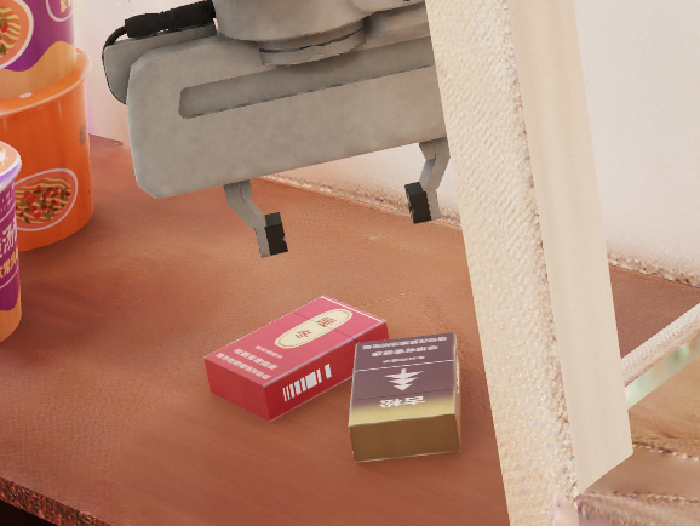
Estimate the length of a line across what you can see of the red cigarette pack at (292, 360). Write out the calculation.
Physical span: about 9.8 cm
Endpoints: (221, 397), (377, 316)
Span in the image = sqrt((377 - 221)^2 + (397 - 316)^2) = 176 px
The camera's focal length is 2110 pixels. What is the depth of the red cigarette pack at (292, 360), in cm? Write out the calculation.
Distance = focal length * physical span / span in the image = 2110 * 9.8 / 176 = 117.5 cm
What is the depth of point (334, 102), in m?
1.054
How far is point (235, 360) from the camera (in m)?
1.159
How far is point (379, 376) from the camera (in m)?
1.120
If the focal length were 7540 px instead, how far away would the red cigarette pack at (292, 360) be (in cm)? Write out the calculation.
Distance = focal length * physical span / span in the image = 7540 * 9.8 / 176 = 419.8 cm
